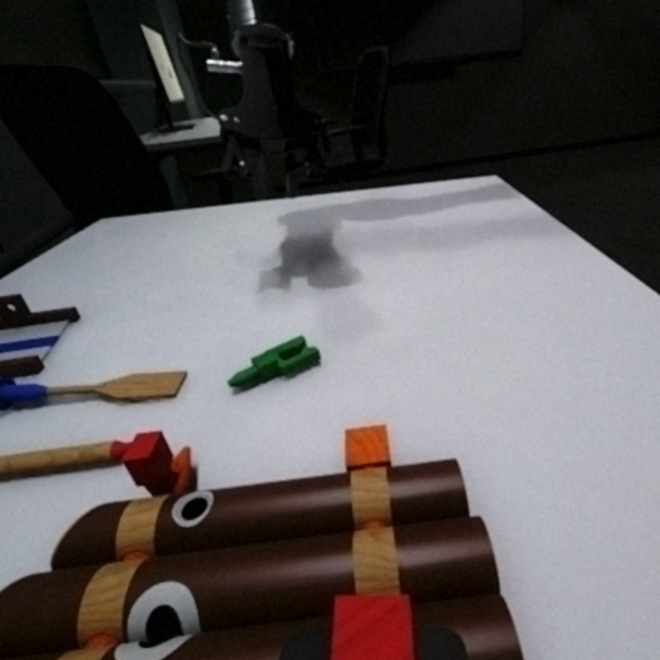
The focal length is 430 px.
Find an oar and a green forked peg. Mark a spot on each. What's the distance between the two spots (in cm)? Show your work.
Oar: at (0, 393), depth ≈ 29.4 cm
Green forked peg: at (265, 366), depth ≈ 29.4 cm
Offset across the image ≈ 18.4 cm
Depth offset = 29.4 − 29.4 = 0.0 cm
Total distance = √(offset across the image² + depth offset²) = √(18.4² + 0.0²) = 18.4 cm
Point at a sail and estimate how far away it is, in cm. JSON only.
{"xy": [12, 350], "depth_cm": 36.8}
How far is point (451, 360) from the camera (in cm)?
30.2
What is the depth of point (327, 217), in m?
0.63
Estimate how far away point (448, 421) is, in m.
0.25
